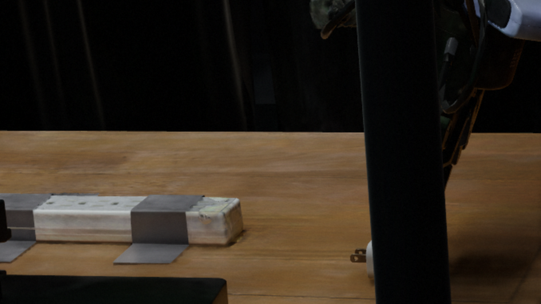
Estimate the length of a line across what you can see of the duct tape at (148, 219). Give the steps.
Physical span ≈ 4.9 cm
Edges: (130, 219), (188, 238)
Span in pixels = √((188 − 130)² + (238 − 219)²) = 61 px
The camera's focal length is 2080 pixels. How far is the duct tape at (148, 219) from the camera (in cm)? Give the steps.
Distance = focal length × physical span / span in pixels = 2080 × 4.9 / 61 = 167.1 cm
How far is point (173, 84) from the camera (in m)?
2.02
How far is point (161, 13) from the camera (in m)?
2.00
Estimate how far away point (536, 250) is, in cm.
154.2
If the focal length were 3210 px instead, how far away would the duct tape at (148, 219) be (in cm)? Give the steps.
Distance = focal length × physical span / span in pixels = 3210 × 4.9 / 61 = 257.9 cm
